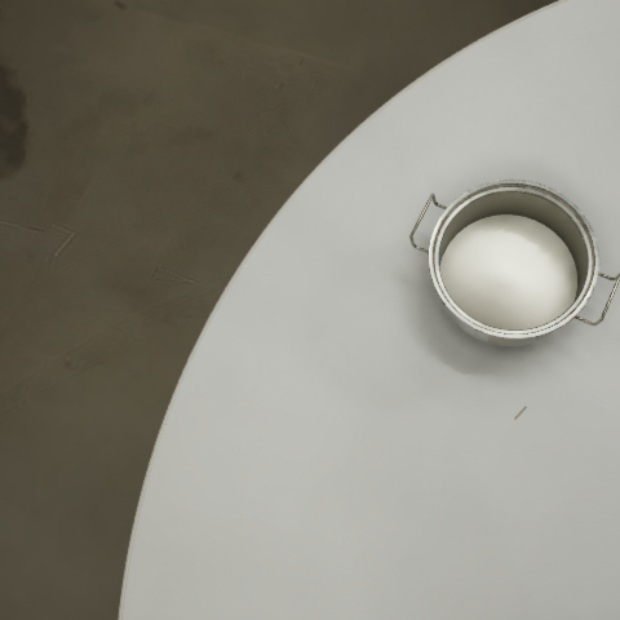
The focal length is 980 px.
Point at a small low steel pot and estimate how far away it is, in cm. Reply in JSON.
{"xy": [521, 269], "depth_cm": 61.2}
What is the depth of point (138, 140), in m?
1.49
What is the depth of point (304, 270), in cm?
62.4
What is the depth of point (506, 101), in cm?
65.2
